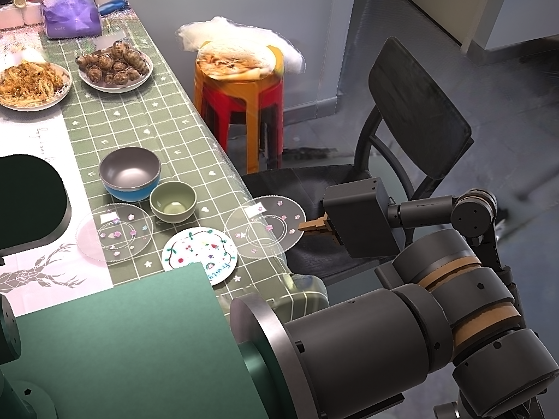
<question>Distance from the point at (185,370) to the blue bowl seen at (118,173)?</question>
<answer>0.845 meters</answer>
<question>What is the distance between the camera and the blue bowl seen at (118,173)?</question>
<answer>1.155 meters</answer>
<question>What distance separates the chair seen at (409,112) from the camera?</question>
<answer>1.375 meters</answer>
<question>Please report the distance between the lens and the clear plate seen at (273,218).</question>
<answer>0.977 meters</answer>
<question>Quick one: the point at (385,228) nearer the lens than the green bowl seen at (177,196)? (yes/no)</question>
<answer>yes</answer>
<question>Which is nearer in depth, the point at (409,248) or the point at (149,400)?</question>
<answer>the point at (149,400)</answer>
<question>Which would the camera see as farther away: the point at (185,370) or the point at (305,357)?</question>
<answer>the point at (305,357)</answer>
<question>From the camera, how far is the point at (339,232)?</question>
<answer>0.883 meters</answer>
